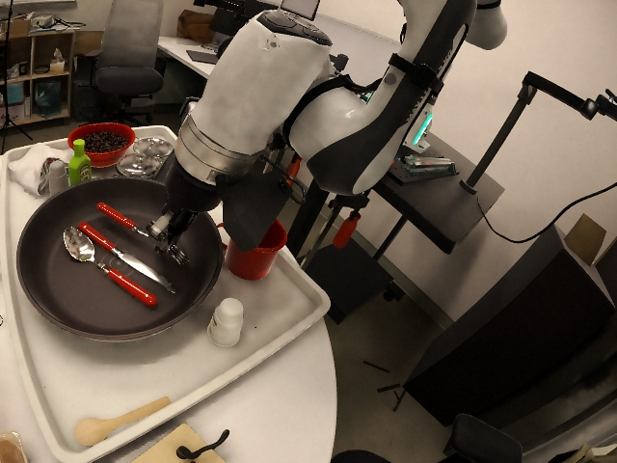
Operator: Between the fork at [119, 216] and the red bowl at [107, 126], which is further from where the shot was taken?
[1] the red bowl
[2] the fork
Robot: [1] the red bowl
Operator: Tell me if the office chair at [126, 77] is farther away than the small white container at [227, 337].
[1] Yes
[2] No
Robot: [1] Yes
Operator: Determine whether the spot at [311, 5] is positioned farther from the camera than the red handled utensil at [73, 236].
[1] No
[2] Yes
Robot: [2] Yes
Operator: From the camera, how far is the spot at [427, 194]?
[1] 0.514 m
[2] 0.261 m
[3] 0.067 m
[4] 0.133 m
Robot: [1] 0.514 m
